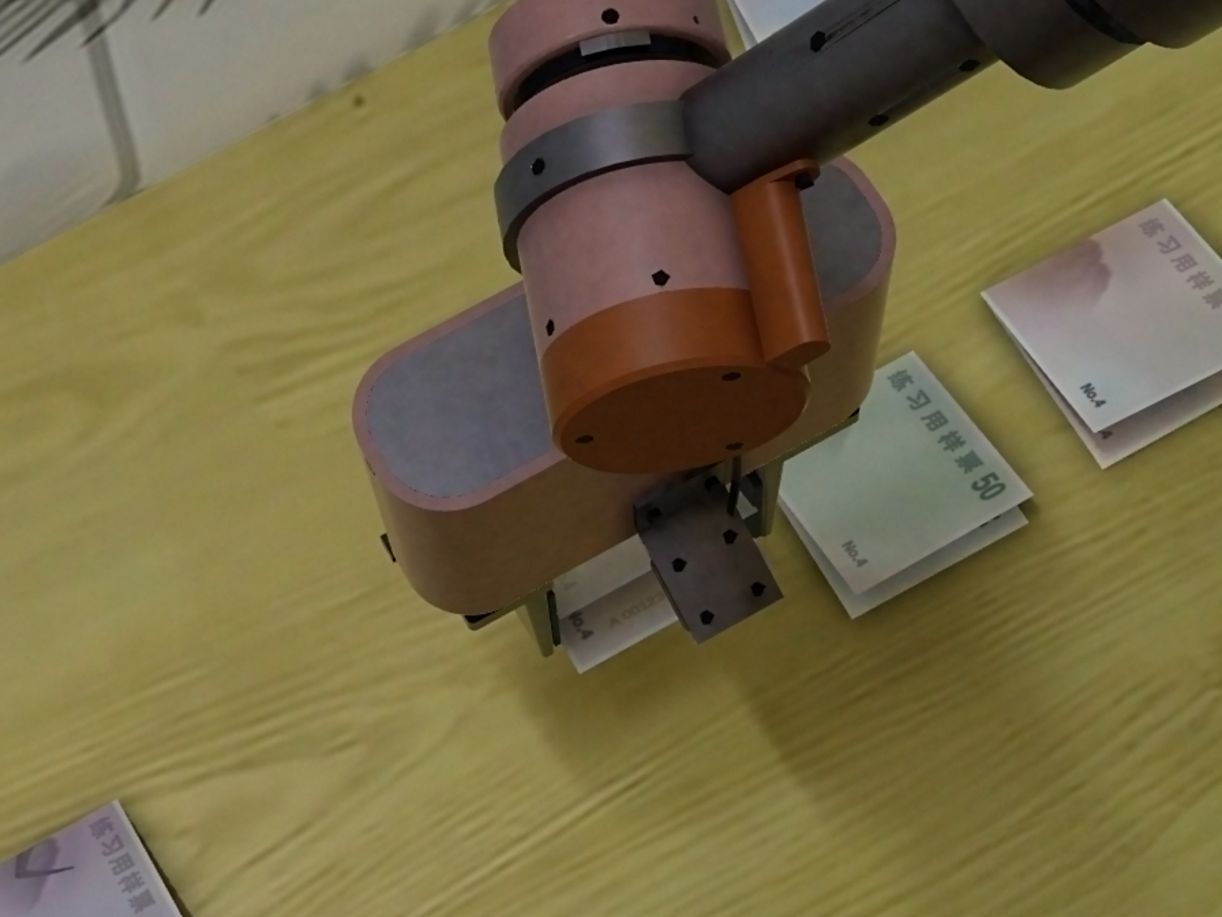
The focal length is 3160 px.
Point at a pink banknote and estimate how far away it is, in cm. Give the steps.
Position in the image: (1127, 360)
Edges: (1081, 241), (1182, 424)
Size in pixels = sqrt((1182 - 1081)^2 + (424 - 241)^2) = 209 px
Actual size: about 7.4 cm
Distance = focal length * actual size / size in pixels = 3160 * 7.4 / 209 = 111.9 cm
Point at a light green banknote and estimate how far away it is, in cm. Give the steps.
Position in the image: (929, 494)
Edges: (803, 541), (978, 429)
Size in pixels = sqrt((978 - 803)^2 + (541 - 429)^2) = 208 px
Actual size: about 6.9 cm
Distance = focal length * actual size / size in pixels = 3160 * 6.9 / 208 = 104.8 cm
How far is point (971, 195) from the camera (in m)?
1.094
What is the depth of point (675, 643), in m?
1.033
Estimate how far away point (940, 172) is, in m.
1.098
